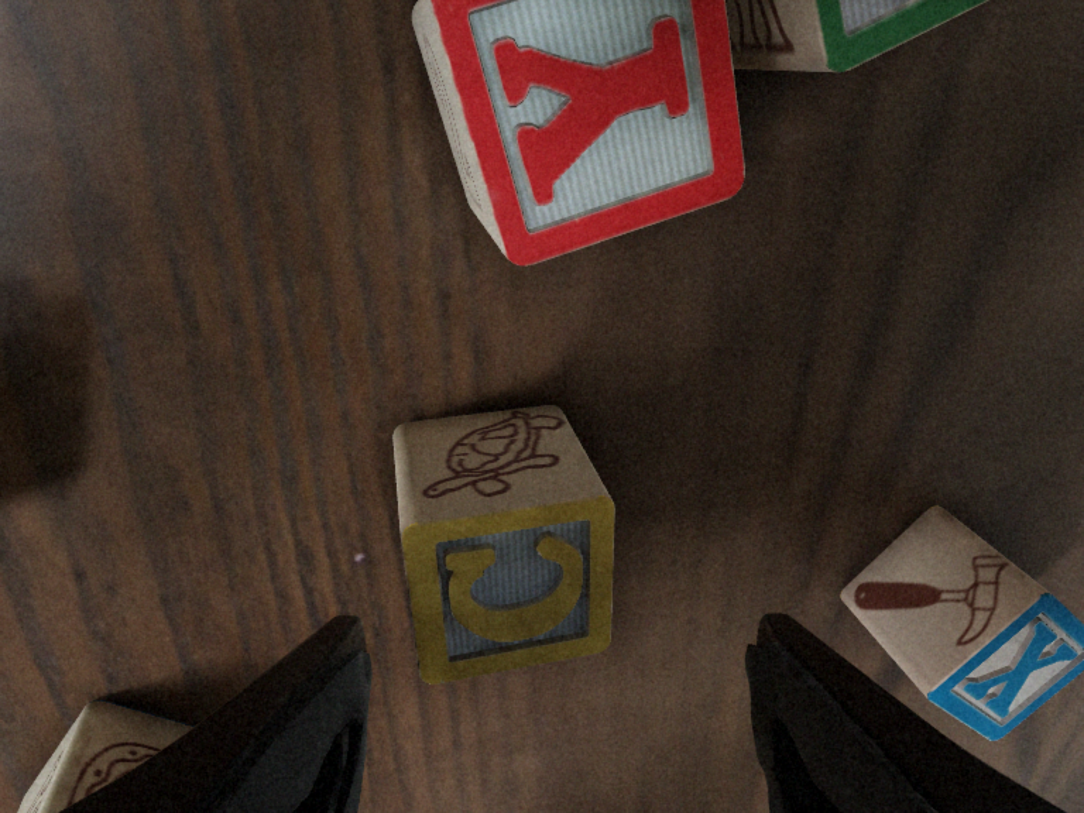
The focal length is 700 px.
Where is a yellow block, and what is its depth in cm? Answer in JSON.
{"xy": [528, 500], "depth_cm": 9.7}
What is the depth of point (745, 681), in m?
0.17
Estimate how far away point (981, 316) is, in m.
0.14
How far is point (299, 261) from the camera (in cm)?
10.5
